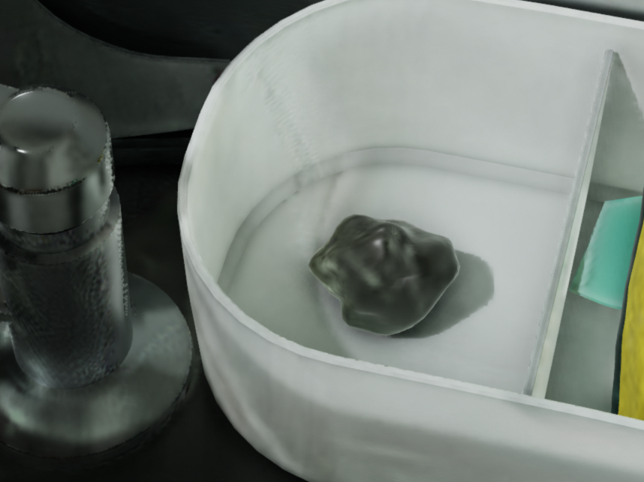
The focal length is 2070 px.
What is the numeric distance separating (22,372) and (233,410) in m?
0.05

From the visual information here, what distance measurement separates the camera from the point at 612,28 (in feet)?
1.53

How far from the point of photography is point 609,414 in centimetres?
41.3

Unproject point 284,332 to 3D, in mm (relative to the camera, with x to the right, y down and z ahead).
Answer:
(-9, 22, 489)

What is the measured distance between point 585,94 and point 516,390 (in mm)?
72

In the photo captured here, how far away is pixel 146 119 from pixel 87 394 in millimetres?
77

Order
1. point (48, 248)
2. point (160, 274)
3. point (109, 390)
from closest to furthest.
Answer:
1. point (48, 248)
2. point (109, 390)
3. point (160, 274)

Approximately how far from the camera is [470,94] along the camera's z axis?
1.625 feet

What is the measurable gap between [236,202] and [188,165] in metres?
0.05

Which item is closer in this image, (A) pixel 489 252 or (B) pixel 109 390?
(B) pixel 109 390

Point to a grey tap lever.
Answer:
(31, 190)

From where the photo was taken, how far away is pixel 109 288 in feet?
1.45

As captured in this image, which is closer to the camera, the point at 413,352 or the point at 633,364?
the point at 633,364

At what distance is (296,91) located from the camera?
1.598 ft

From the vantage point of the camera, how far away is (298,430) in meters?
0.45

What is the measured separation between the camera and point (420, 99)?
1.642 ft

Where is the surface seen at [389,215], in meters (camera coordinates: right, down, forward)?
(0.017, -0.006, 0.508)

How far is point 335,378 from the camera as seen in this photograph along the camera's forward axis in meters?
0.42
